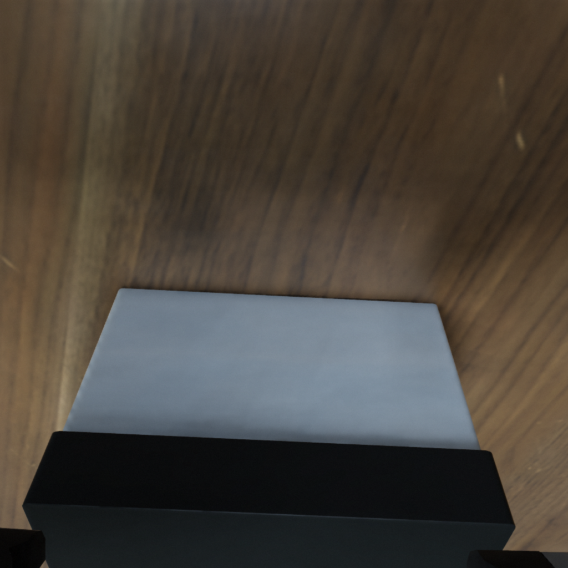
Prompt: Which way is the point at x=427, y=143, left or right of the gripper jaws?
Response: Right!

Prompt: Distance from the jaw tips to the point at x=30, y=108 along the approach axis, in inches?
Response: Looks like 2.9 inches.

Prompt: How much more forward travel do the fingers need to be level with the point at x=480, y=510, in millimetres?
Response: Close to 43 millimetres.

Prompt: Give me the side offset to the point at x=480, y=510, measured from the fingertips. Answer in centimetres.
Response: 5.1 centimetres to the right.

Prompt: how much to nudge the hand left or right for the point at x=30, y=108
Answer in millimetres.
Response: Around 64 millimetres to the left.

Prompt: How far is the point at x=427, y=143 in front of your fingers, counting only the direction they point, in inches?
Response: That'd be 3.0 inches.

